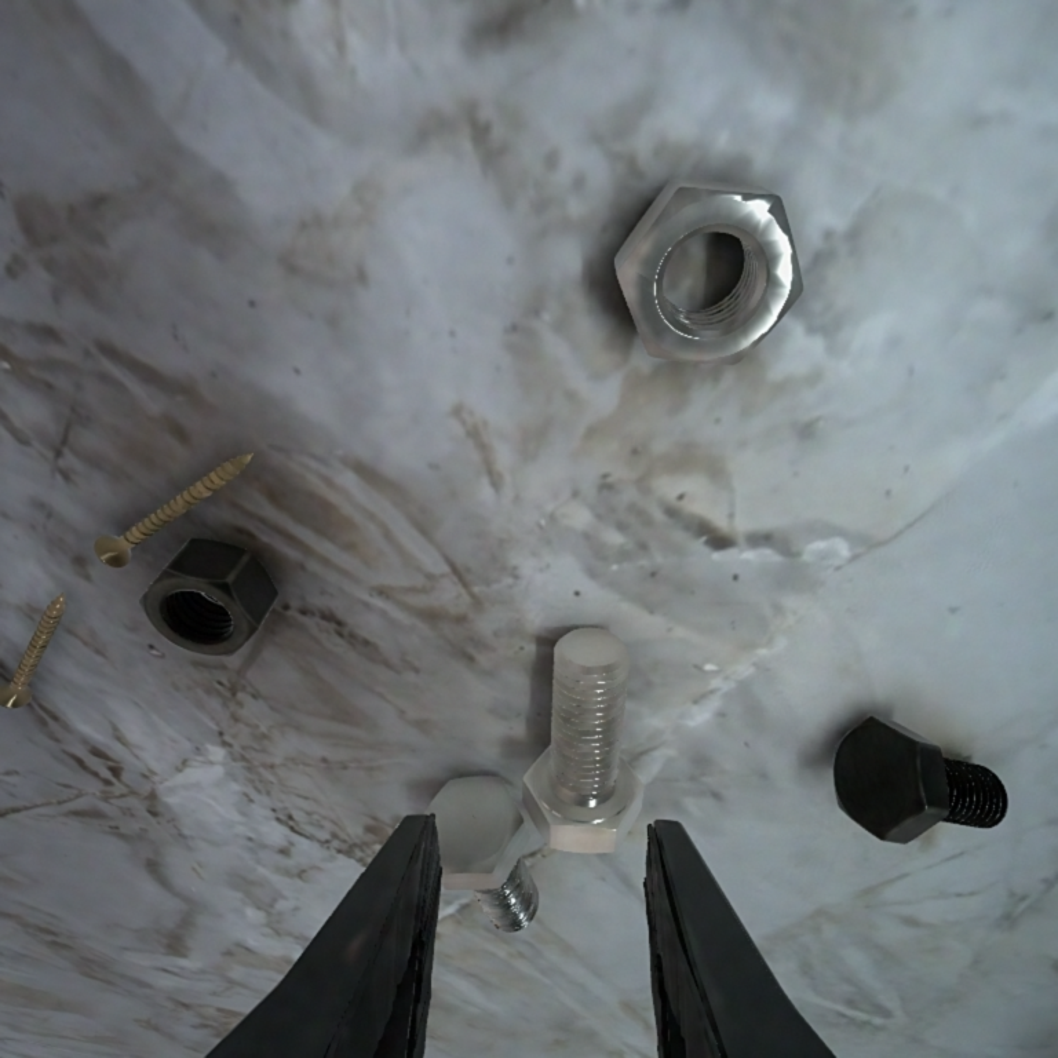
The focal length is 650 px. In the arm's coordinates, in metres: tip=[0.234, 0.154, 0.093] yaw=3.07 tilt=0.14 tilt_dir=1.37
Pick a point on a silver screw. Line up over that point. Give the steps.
Silver screw: at (493, 853)
Going straight down, the gripper lands at: (555, 624)
Gap right in the image: about -0.013 m
Gap up in the image: about -0.051 m
Image right, in the arm's axes = (cos(yaw), sin(yaw)) = (cos(3.07), sin(3.07)) = (-0.997, 0.072)
Image up, in the arm's axes = (-sin(yaw), cos(yaw)) = (-0.072, -0.997)
Move = gap right * image right + gap up * image up = -0.013 * (-0.997, 0.072) + (-0.051) * (-0.072, -0.997) = (0.017, 0.050) m
New position = tip + move = (0.234, 0.154) + (0.017, 0.050) = (0.251, 0.204) m
Length of the move = sqrt(0.017^2 + 0.050^2) = 0.053 m
Lined up to begin with (within 0.02 m)? 0.053 >= 0.02, so no
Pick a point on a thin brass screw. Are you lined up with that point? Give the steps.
Thin brass screw: at (109, 550)
Going straight down, the gripper lands at: (555, 624)
Gap right in the image: about -0.086 m
Gap up in the image: about 0.022 m
Image right, in the arm's axes = (cos(yaw), sin(yaw)) = (cos(3.07), sin(3.07)) = (-0.997, 0.072)
Image up, in the arm's axes = (-sin(yaw), cos(yaw)) = (-0.072, -0.997)
Move = gap right * image right + gap up * image up = -0.086 * (-0.997, 0.072) + 0.022 * (-0.072, -0.997) = (0.084, -0.028) m
New position = tip + move = (0.234, 0.154) + (0.084, -0.028) = (0.318, 0.126) m
Length of the move = sqrt(0.084^2 + (-0.028)^2) = 0.089 m
Lined up (within 0.02 m)? 0.089 >= 0.02, so no
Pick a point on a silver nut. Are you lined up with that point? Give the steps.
Silver nut: at (711, 204)
Going straight down, the gripper lands at: (555, 624)
Gap right in the image: about 0.021 m
Gap up in the image: about 0.082 m
Image right, in the arm's axes = (cos(yaw), sin(yaw)) = (cos(3.07), sin(3.07)) = (-0.997, 0.072)
Image up, in the arm's axes = (-sin(yaw), cos(yaw)) = (-0.072, -0.997)
Move = gap right * image right + gap up * image up = 0.021 * (-0.997, 0.072) + 0.082 * (-0.072, -0.997) = (-0.027, -0.080) m
New position = tip + move = (0.234, 0.154) + (-0.027, -0.080) = (0.207, 0.074) m
Length of the move = sqrt((-0.027)^2 + (-0.080)^2) = 0.084 m
Lined up (within 0.02 m)? 0.084 >= 0.02, so no
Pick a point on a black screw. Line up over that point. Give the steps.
Black screw: at (925, 787)
Going straight down, the gripper lands at: (555, 624)
Gap right in the image: about 0.074 m
Gap up in the image: about -0.023 m
Image right, in the arm's axes = (cos(yaw), sin(yaw)) = (cos(3.07), sin(3.07)) = (-0.997, 0.072)
Image up, in the arm's axes = (-sin(yaw), cos(yaw)) = (-0.072, -0.997)
Move = gap right * image right + gap up * image up = 0.074 * (-0.997, 0.072) + (-0.023) * (-0.072, -0.997) = (-0.072, 0.028) m
New position = tip + move = (0.234, 0.154) + (-0.072, 0.028) = (0.162, 0.182) m
Length of the move = sqrt((-0.072)^2 + 0.028^2) = 0.077 m
Lined up to begin with (within 0.02 m)? 0.077 >= 0.02, so no
